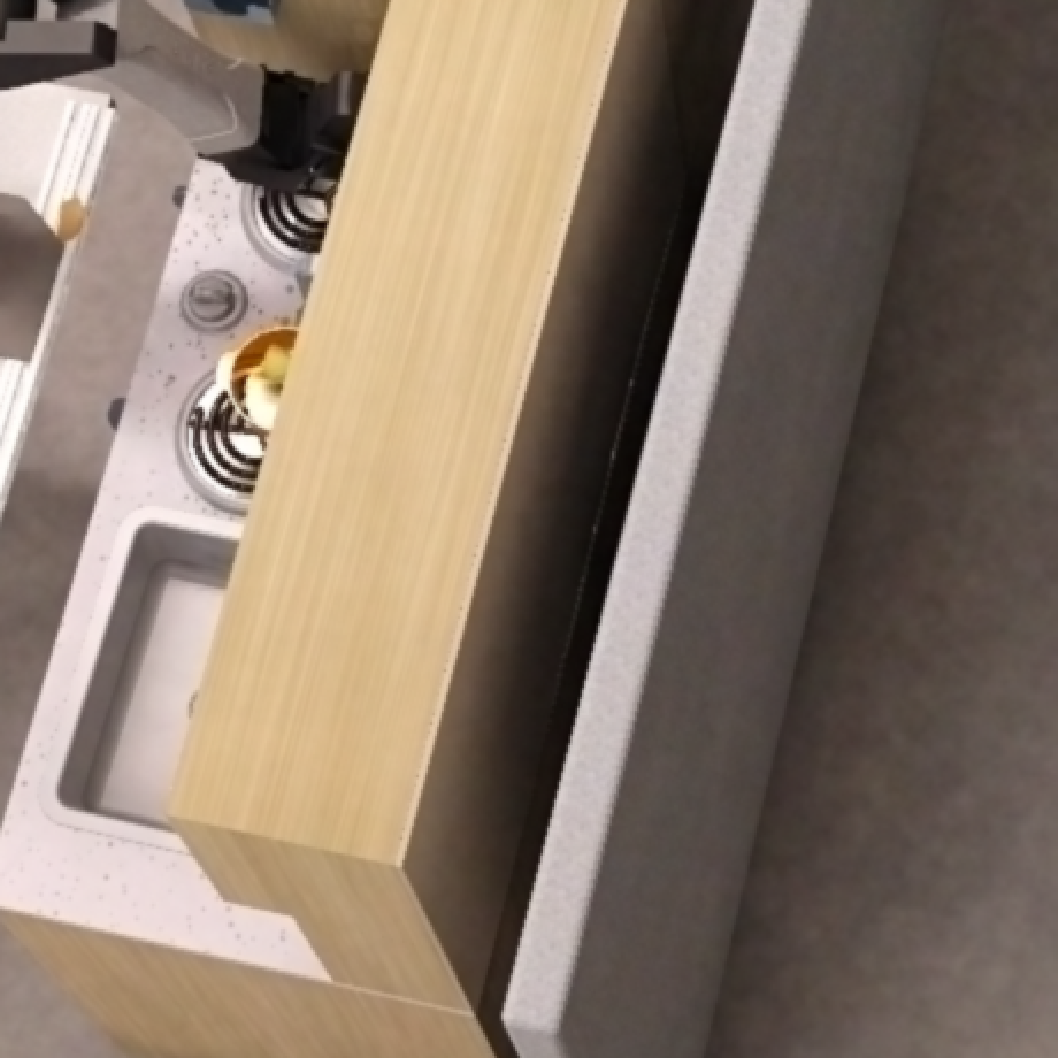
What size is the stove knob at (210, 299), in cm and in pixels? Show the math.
Physical span ≈ 3.6 cm
Endpoints: (188, 299), (234, 299)
Apparent span = 234 - 188 = 46 px
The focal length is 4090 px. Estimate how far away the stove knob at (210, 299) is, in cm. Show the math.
Distance from the camera = focal length × physical span / apparent span = 4090 × 3.6 / 46 = 320.1 cm
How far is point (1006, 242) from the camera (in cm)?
383.6
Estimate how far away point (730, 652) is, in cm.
312.9
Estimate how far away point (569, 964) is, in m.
2.61
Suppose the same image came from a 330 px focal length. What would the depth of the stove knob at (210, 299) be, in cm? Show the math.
Distance from the camera = focal length × physical span / apparent span = 330 × 3.6 / 46 = 25.8 cm
